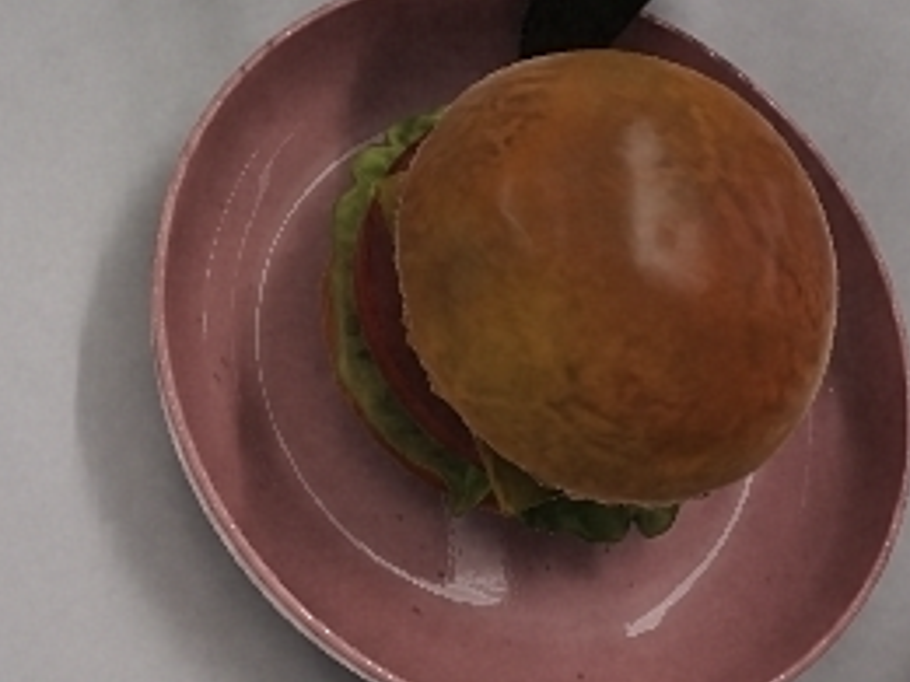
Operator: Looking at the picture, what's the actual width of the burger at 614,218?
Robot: 4.5 inches
